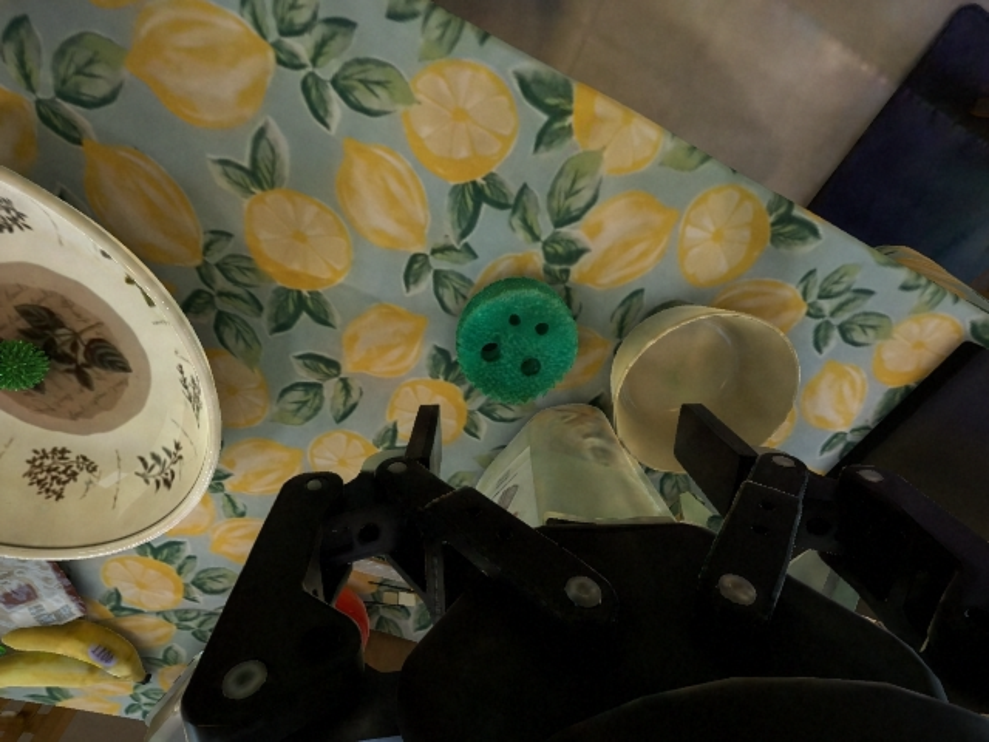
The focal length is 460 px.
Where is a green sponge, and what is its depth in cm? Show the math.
Position in the image: (521, 305)
Endpoints: (466, 378), (565, 304)
Size in pixels = sqrt((565 - 466)^2 + (378 - 304)^2) = 124 px
True size ≈ 9.6 cm
Distance = focal length * true size / size in pixels = 460 * 9.6 / 124 = 35.6 cm
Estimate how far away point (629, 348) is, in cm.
35.7
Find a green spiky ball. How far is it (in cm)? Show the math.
Position in the image: (28, 370)
Endpoints: (24, 343), (24, 389)
Size in pixels = 389 - 343 = 46 px
True size ≈ 3.5 cm
Distance = focal length * true size / size in pixels = 460 * 3.5 / 46 = 35.0 cm
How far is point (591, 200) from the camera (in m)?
0.345
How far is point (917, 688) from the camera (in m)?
0.066
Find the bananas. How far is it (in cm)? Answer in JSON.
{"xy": [110, 654], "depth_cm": 51.6}
